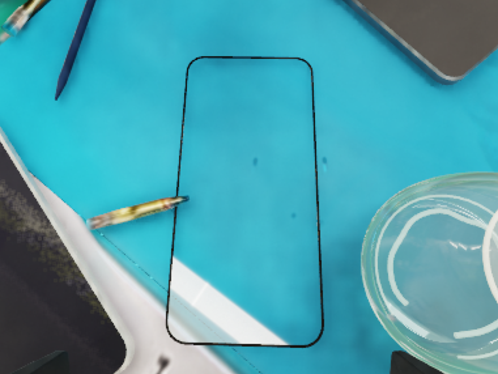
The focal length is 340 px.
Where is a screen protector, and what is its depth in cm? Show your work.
Location: (246, 160)
Endpoints: (245, 56), (245, 346)
Apparent size = 346 − 56 = 290 px
True size ≈ 14.8 cm
Distance = focal length × true size ÷ apparent size = 340 × 14.8 ÷ 290 = 17.4 cm
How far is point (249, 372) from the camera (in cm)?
15.0
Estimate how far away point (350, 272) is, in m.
0.16
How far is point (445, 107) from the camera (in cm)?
18.6
